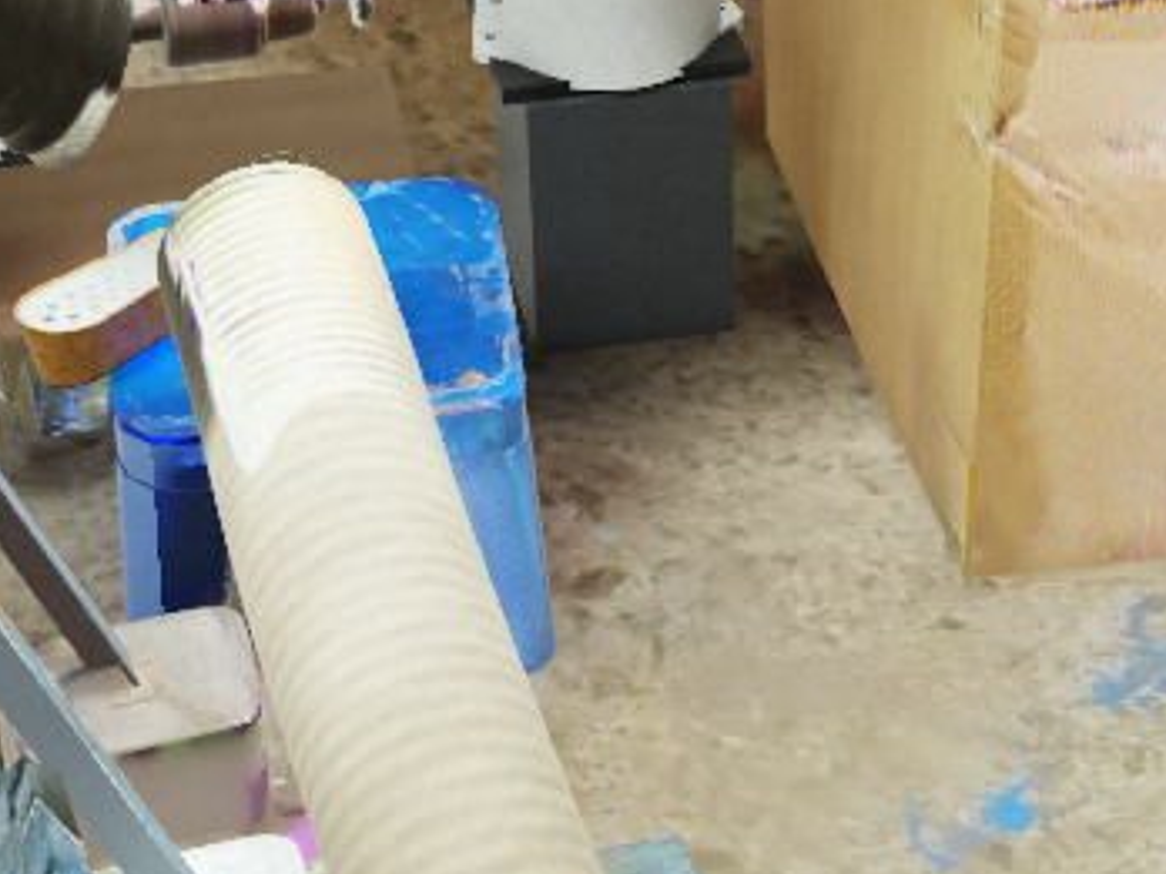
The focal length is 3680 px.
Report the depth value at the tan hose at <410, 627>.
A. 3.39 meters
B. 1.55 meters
B. 1.55 meters
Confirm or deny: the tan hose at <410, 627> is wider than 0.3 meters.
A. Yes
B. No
B. No
